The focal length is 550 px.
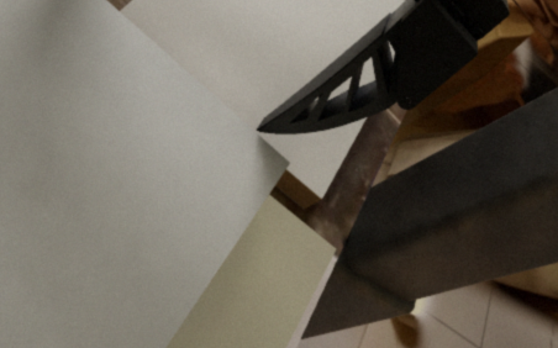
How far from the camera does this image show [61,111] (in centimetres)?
19.5

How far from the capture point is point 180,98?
0.721ft

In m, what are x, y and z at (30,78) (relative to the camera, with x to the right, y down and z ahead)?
(-0.079, -0.030, 0.194)

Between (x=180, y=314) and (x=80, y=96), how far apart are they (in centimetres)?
8.1

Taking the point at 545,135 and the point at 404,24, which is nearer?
the point at 404,24

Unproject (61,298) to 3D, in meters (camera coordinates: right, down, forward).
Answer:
(-0.065, 0.038, 0.173)

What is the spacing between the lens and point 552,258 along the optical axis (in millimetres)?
423

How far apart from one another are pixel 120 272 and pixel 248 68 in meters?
0.13

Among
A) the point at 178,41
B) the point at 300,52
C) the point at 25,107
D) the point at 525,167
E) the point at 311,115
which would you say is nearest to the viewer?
the point at 25,107

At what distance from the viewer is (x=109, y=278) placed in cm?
18.2

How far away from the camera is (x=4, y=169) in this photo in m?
0.18

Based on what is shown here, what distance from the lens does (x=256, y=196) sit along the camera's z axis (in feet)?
0.72

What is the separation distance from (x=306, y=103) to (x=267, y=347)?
4.15 inches

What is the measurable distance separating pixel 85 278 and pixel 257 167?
78 mm

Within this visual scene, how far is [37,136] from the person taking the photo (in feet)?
0.62

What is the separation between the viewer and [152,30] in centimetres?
25.9

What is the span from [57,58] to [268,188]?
0.09 metres

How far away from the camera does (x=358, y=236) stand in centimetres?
55.0

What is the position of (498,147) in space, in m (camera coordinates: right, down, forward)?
(0.176, -0.022, 0.427)

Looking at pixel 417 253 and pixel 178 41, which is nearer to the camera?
pixel 178 41

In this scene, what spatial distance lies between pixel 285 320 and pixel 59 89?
12.9 centimetres

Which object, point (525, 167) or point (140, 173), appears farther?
point (525, 167)

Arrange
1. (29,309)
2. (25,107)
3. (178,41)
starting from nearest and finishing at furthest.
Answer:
(29,309), (25,107), (178,41)
